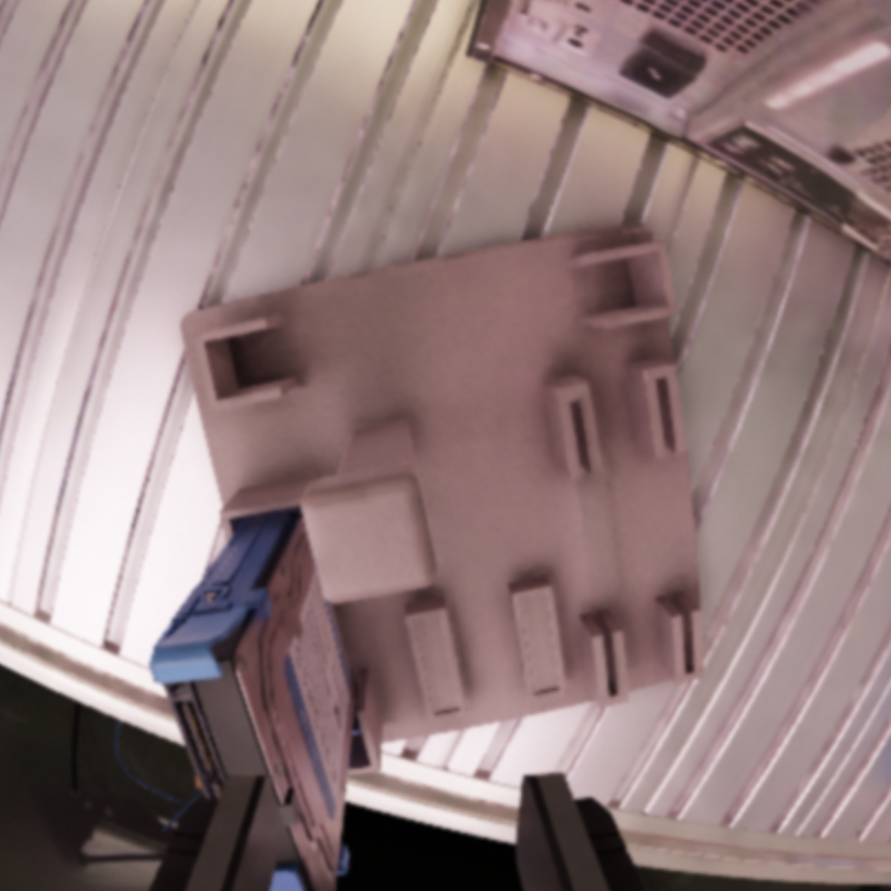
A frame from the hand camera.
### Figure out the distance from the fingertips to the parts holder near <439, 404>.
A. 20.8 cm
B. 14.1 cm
A

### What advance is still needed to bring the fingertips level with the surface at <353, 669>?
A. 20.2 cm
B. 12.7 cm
A

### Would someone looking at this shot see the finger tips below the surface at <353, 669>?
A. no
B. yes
B

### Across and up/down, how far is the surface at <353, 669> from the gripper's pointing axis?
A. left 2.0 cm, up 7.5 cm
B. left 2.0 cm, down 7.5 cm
B

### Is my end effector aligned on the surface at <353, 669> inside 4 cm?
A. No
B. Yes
A

